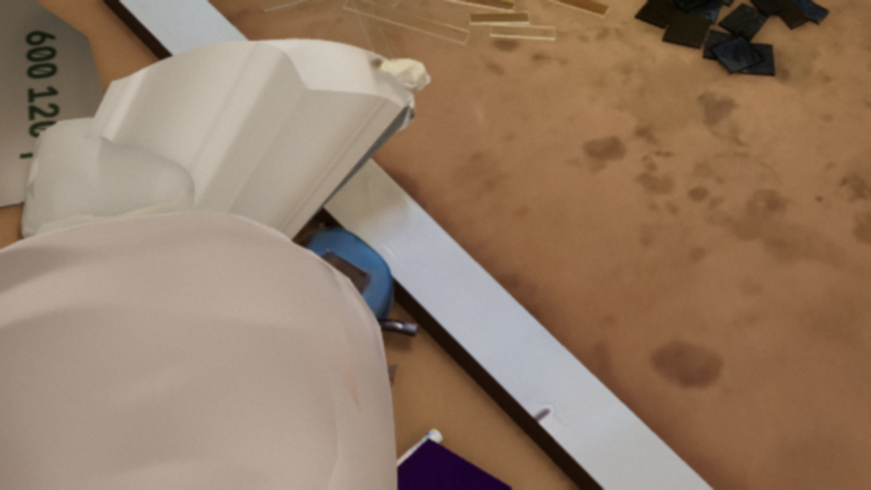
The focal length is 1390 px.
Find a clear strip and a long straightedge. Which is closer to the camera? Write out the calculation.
Clear strip: pixel (403, 21), depth ≈ 101.4 cm
Long straightedge: pixel (496, 350), depth ≈ 82.3 cm
Comparison: 82.3 < 101.4
Closer: long straightedge
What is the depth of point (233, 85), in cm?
82.5
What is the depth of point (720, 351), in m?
0.858
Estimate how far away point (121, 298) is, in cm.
67.0
